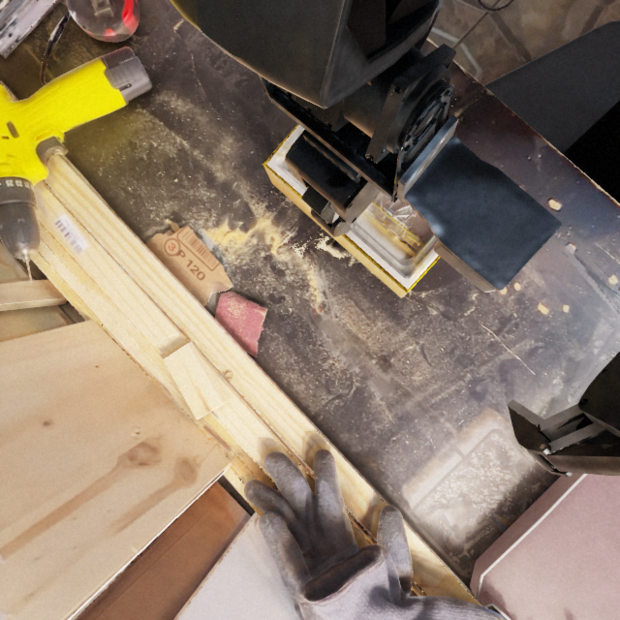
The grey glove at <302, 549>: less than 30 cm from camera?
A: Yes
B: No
B
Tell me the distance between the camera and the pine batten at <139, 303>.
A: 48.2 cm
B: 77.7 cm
A
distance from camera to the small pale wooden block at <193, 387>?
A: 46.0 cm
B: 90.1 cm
A
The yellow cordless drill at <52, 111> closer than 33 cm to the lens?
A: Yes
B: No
B
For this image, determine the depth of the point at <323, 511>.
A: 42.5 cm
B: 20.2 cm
A
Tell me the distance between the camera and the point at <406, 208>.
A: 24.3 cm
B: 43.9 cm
B
